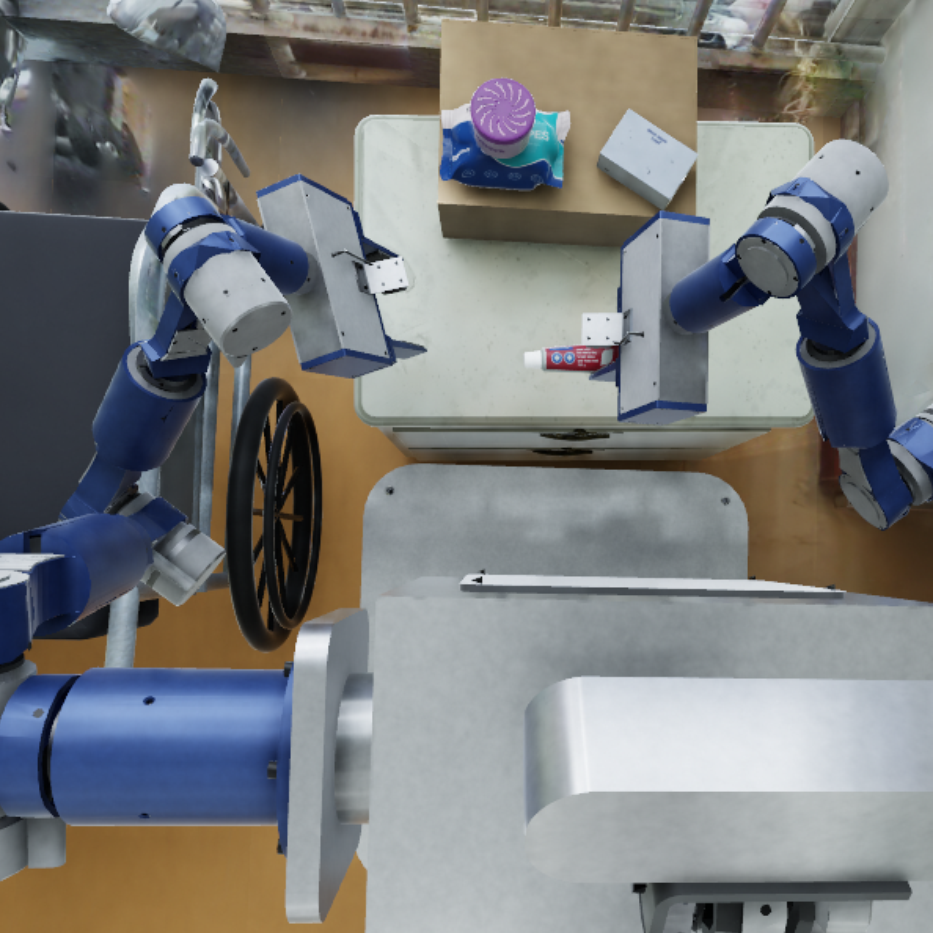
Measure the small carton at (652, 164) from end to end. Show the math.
Physical span ≈ 8.7 cm
Endpoints: (611, 136), (681, 183)
Span in the image = √((681 - 611)² + (183 - 136)²) = 84 px
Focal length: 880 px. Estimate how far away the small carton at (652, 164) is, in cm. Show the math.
Distance from the camera = focal length · physical span / span in the image = 880 · 8.7 / 84 = 91.1 cm
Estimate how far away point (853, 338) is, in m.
0.61
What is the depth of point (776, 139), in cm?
107.3
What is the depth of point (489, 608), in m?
0.40
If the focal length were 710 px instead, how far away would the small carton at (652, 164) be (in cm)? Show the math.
Distance from the camera = focal length · physical span / span in the image = 710 · 8.7 / 84 = 73.5 cm
